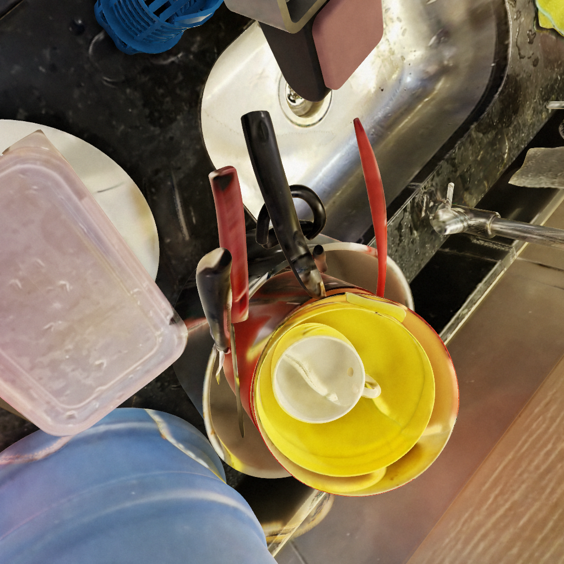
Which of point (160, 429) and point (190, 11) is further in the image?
point (160, 429)

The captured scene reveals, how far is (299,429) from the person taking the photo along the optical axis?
415 millimetres

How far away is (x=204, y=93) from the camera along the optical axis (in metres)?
0.55

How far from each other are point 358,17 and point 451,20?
67.0 centimetres

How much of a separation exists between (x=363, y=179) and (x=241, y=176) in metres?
0.20

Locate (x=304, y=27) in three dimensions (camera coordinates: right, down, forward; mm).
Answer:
(5, -57, 93)

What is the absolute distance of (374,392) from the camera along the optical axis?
0.38 meters

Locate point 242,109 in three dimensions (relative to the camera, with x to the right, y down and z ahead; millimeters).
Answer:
(-57, -245, 586)

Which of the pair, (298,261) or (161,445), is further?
(161,445)

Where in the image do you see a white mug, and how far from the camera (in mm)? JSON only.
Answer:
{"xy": [334, 367], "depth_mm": 421}

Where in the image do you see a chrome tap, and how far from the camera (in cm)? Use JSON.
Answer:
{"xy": [460, 223], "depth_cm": 55.4}

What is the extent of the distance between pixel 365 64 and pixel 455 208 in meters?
0.29

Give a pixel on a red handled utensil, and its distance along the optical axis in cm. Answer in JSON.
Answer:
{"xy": [228, 175], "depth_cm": 26.2}

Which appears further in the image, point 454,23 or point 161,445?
point 454,23

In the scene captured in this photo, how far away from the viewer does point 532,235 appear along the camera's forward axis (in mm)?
501

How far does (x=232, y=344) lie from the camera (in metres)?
0.35

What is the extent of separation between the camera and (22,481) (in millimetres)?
342

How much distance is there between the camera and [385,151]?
0.68m

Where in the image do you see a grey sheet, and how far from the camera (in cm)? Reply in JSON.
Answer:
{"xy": [533, 168], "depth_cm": 53.8}

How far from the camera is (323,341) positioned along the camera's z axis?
0.42 meters

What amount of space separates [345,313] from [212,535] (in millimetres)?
221
